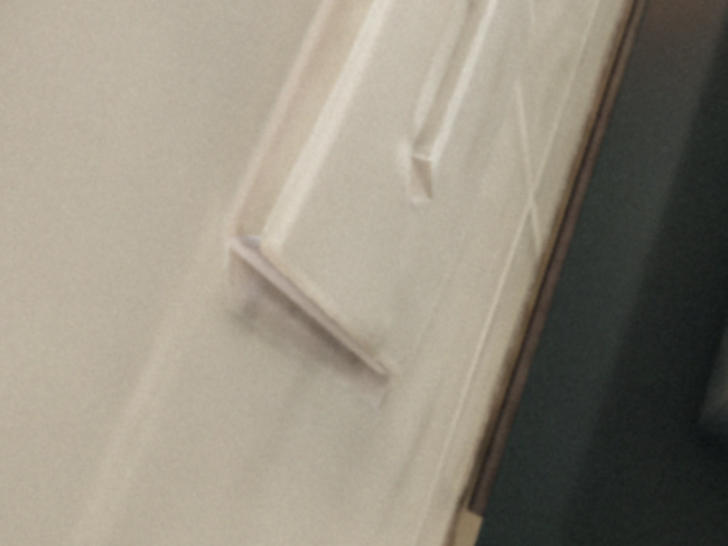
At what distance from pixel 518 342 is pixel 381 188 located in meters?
0.353

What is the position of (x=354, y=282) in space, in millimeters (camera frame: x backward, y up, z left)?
(-168, -2, 2)

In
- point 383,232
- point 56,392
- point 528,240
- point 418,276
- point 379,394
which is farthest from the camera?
point 528,240

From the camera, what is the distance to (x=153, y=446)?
0.127 m

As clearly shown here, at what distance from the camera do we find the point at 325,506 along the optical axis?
0.731ft

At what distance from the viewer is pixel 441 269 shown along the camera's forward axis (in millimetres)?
227

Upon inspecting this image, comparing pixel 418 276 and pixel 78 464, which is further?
pixel 418 276

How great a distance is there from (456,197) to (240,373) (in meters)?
0.089

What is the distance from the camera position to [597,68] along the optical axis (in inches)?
18.97

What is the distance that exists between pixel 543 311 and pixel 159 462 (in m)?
0.346

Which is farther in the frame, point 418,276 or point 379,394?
point 379,394

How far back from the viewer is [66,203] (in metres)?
0.091

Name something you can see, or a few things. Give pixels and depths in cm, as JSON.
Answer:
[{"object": "white wall switch rocker", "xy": [433, 163], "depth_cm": 17.5}]

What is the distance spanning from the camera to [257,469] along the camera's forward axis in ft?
0.558

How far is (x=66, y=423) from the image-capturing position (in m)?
0.105

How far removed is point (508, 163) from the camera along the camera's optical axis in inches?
12.50

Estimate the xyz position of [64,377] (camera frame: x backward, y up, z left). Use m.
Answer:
(-0.101, -0.012, 0.034)

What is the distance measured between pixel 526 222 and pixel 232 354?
10.83 inches
